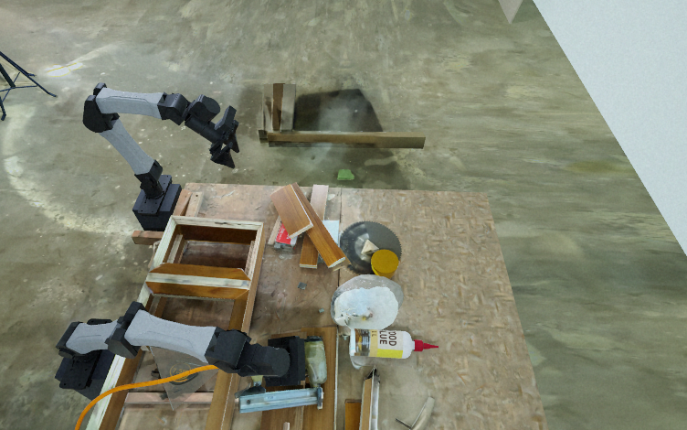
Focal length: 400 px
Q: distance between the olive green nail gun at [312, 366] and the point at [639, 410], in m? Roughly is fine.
1.73 meters
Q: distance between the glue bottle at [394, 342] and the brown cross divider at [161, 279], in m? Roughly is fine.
0.70 meters
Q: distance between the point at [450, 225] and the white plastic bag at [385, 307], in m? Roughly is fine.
0.52 meters
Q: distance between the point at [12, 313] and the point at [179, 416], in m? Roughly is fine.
1.61 meters
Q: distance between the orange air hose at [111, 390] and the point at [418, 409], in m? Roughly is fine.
0.78 meters
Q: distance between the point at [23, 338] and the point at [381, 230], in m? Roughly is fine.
1.87 meters
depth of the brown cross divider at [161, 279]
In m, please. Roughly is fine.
1.19 meters
